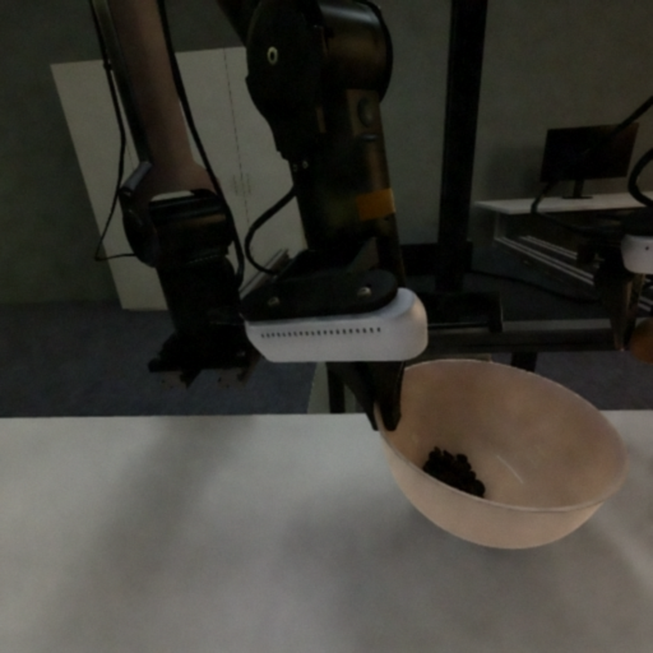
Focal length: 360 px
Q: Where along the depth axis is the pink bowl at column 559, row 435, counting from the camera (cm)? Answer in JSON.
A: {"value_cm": 26.1}
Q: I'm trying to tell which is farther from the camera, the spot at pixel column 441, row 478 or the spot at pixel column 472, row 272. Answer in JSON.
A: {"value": "spot at pixel column 472, row 272"}
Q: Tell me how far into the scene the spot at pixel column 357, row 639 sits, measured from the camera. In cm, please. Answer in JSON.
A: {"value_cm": 20.7}
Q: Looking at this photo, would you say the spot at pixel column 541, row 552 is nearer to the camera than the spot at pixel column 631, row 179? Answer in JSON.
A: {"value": true}
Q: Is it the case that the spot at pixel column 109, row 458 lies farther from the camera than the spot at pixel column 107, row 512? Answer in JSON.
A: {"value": true}
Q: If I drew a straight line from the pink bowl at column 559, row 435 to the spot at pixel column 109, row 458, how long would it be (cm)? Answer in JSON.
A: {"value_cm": 40.1}
